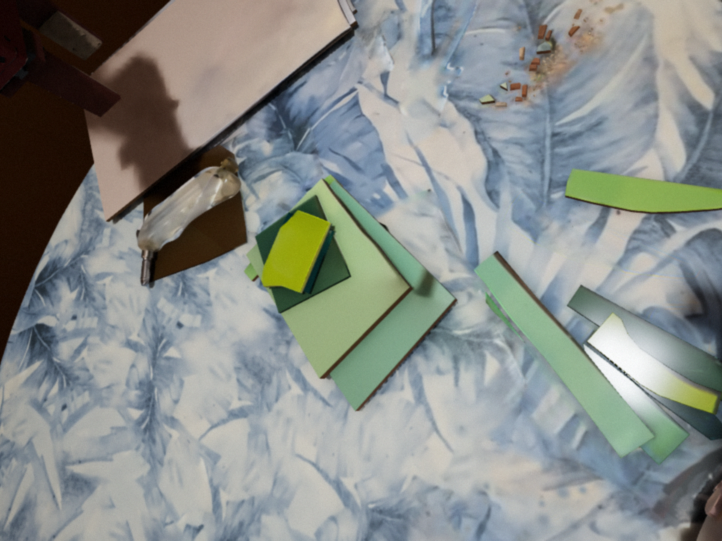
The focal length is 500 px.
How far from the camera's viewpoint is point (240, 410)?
17.06 inches

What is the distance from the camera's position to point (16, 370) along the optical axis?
22.59 inches

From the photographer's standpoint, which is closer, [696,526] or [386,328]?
[696,526]

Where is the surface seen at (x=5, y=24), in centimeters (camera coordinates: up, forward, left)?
(14.3, 28.1, 20.6)

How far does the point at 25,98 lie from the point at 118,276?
2.001ft

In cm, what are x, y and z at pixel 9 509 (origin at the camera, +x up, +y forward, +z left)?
(-26.2, 53.2, 38.6)

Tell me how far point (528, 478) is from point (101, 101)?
0.402m

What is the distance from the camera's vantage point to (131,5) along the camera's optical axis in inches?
39.72

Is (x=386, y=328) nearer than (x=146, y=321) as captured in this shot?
Yes

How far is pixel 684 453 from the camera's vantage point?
300 mm

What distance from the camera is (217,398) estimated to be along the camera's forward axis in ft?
1.463

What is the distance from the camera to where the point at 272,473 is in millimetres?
408

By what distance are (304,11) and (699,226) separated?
38.1 centimetres

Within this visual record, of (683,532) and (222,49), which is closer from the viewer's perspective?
(683,532)

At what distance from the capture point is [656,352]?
31.2 cm

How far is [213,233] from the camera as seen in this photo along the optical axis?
483mm

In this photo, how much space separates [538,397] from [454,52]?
0.282 meters
